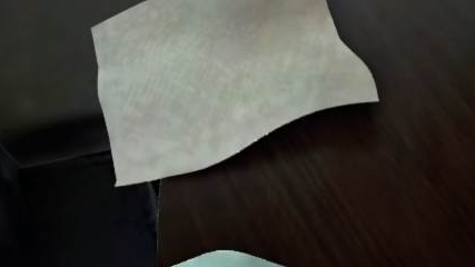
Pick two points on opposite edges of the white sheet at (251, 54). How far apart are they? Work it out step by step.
Physical size ≈ 12.2 cm
Opposite edges: (102, 112), (333, 23)
Size in pixels = √((333 − 102)² + (112 − 23)²) = 248 px
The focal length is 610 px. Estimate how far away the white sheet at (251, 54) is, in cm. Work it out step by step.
Distance = focal length × physical size ÷ size in pixels = 610 × 12.2 ÷ 248 = 30.0 cm
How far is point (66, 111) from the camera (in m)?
1.078
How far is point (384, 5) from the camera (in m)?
0.327
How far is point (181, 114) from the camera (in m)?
0.283
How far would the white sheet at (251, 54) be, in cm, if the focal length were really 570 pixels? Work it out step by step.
Distance = focal length × physical size ÷ size in pixels = 570 × 12.2 ÷ 248 = 28.0 cm
